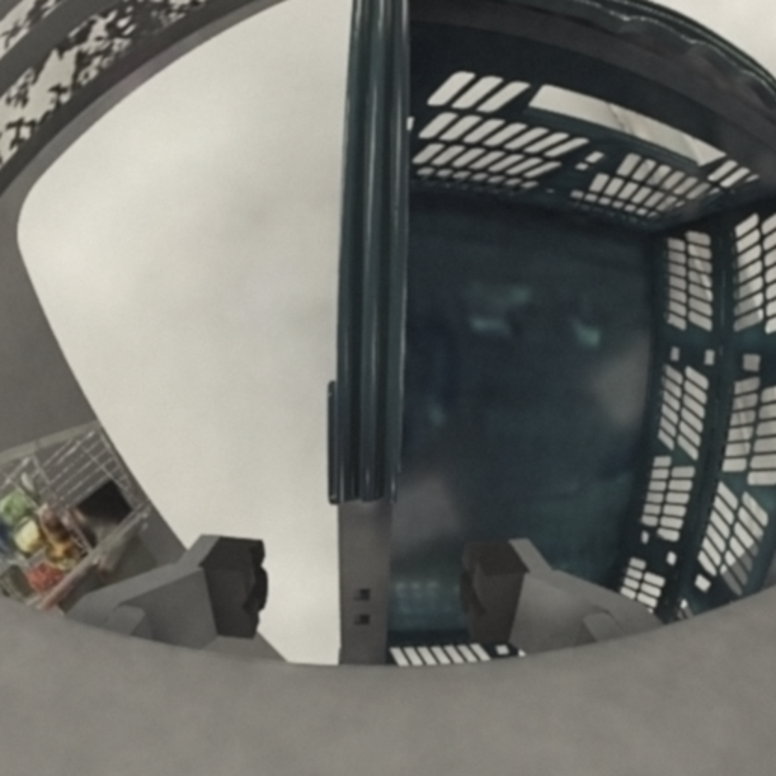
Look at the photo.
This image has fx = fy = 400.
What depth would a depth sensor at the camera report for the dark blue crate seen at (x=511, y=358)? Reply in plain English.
That's 8.7 inches.
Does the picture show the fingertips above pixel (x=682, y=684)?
Yes.
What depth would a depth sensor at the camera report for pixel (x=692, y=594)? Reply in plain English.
That's 6.5 inches.
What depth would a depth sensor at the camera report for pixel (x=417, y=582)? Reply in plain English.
That's 9.8 inches.
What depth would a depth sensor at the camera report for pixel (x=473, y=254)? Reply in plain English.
That's 8.2 inches.
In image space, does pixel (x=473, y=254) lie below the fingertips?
No.
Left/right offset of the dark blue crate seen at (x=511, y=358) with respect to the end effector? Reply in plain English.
Close to 3.3 inches to the right.
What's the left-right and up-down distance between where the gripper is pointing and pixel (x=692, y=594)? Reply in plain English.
It needs 7.2 inches to the right and 3.1 inches down.
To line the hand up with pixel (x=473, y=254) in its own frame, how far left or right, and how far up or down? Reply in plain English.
To center pixel (x=473, y=254) on the tool axis, the gripper moves 2.4 inches to the right and 4.0 inches up.
